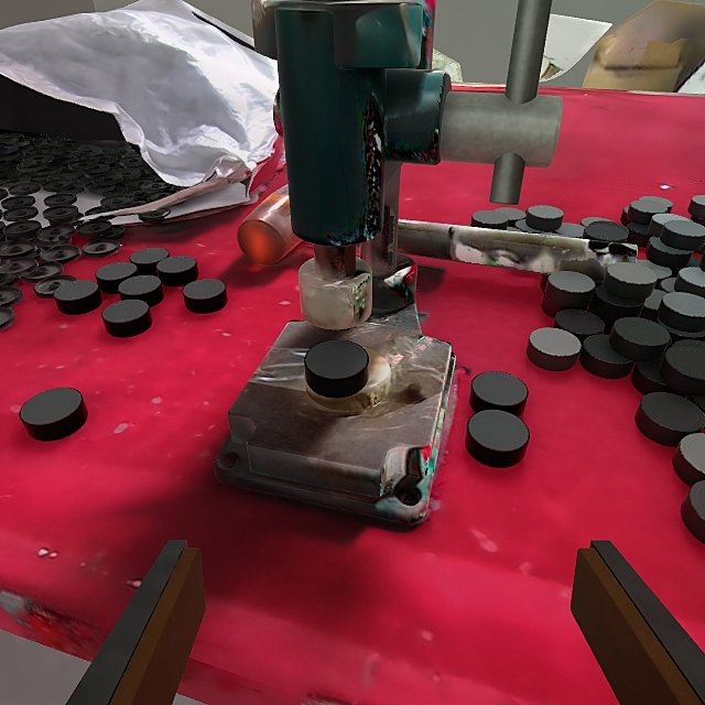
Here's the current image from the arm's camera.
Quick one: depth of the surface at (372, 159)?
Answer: roughly 9.0 in
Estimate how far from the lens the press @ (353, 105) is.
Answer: roughly 8.3 in
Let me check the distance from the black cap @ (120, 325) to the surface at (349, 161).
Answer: roughly 9.8 in
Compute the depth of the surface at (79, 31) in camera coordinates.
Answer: roughly 22.3 in
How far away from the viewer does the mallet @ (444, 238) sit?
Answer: roughly 18.0 in
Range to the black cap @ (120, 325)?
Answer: roughly 15.7 in
